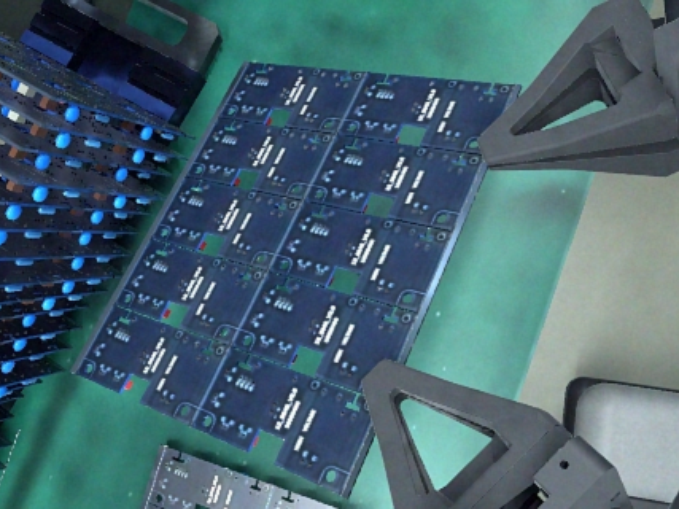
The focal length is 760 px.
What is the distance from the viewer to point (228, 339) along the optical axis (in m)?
0.353

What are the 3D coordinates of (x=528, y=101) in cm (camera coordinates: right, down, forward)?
(8.3, -6.8, 33.8)

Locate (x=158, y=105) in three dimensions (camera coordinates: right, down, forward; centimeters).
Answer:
(-13.5, -11.1, 56.3)

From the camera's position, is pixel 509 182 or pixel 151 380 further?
pixel 509 182

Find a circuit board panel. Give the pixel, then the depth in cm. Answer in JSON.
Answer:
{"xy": [326, 449], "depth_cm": 30.7}

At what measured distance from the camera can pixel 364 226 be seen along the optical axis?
1.154ft

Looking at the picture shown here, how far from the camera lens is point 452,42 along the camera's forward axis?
1.822ft

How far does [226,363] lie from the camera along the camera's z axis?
34.6 centimetres

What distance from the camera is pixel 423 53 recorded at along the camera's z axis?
0.558 metres

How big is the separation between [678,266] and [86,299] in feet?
3.115

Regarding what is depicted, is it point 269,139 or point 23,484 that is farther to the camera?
point 23,484

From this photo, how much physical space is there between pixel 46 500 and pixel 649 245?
38.53 inches

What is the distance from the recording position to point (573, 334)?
1.201 metres

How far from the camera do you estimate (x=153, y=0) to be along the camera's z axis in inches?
22.82

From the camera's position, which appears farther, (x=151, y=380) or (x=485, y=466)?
(x=151, y=380)

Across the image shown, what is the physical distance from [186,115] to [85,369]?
10.22 inches

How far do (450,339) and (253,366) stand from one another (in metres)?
0.213

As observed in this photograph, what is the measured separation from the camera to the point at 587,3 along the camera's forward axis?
54.4 cm
